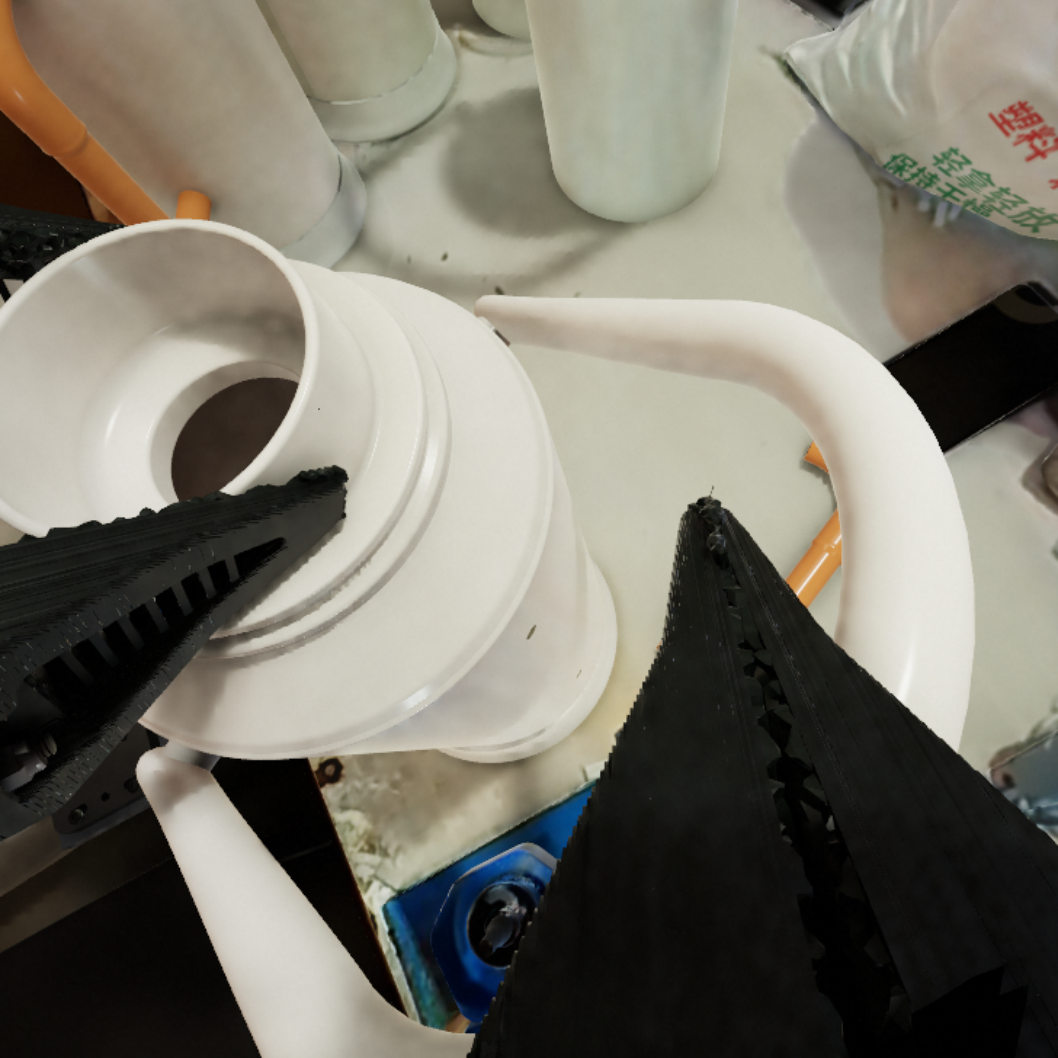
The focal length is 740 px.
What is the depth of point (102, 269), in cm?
16.0
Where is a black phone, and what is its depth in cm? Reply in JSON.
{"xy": [1004, 346], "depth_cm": 55.3}
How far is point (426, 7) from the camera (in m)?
0.63
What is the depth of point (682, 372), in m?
0.20
